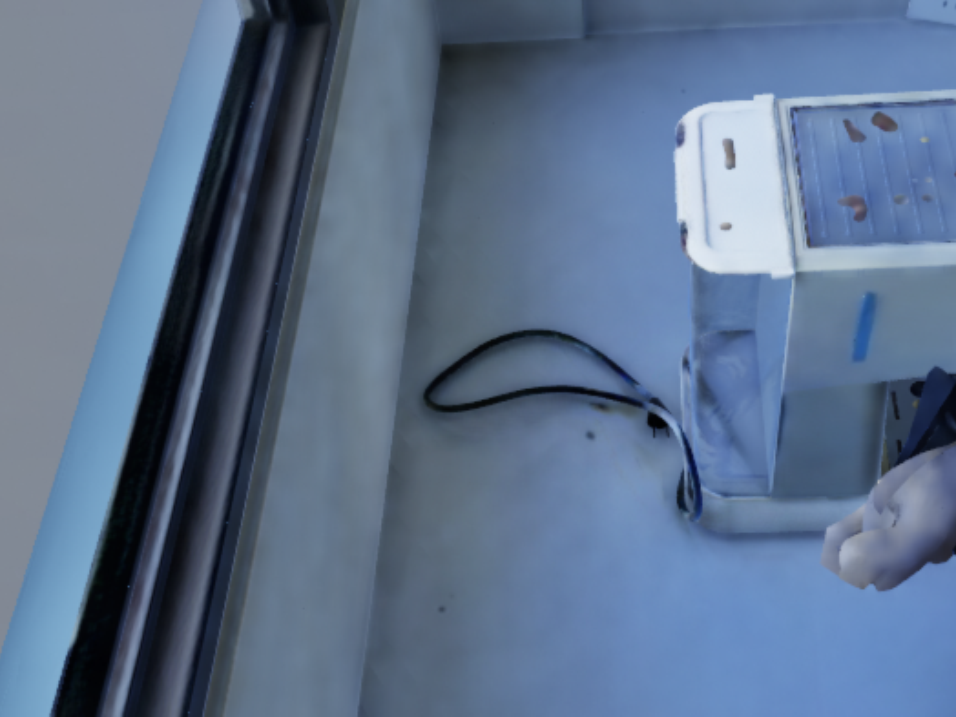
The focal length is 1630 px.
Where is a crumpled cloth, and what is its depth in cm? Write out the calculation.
Pixel: (882, 555)
Edges: (885, 474), (953, 548)
Size in the image = sqrt((953 - 885)^2 + (548 - 474)^2) = 100 px
Actual size ≈ 5.7 cm
Distance from the camera = focal length * actual size / size in the image = 1630 * 5.7 / 100 = 92.9 cm
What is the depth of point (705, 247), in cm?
109.6
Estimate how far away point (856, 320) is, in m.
1.11
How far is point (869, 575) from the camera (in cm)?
89.6
